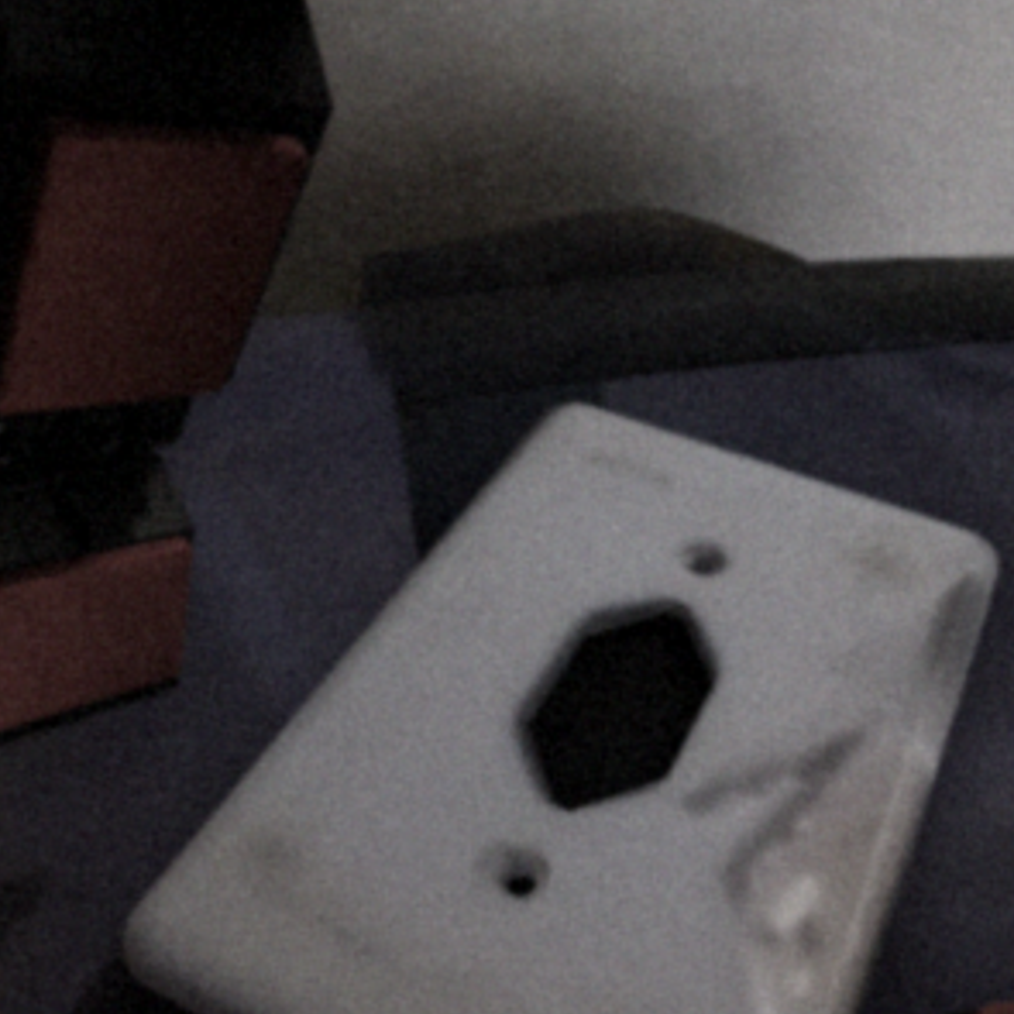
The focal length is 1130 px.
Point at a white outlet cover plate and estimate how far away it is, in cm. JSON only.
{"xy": [833, 671], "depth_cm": 16.2}
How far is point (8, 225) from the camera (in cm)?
9.0
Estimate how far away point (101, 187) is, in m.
0.089
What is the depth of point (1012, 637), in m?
0.175
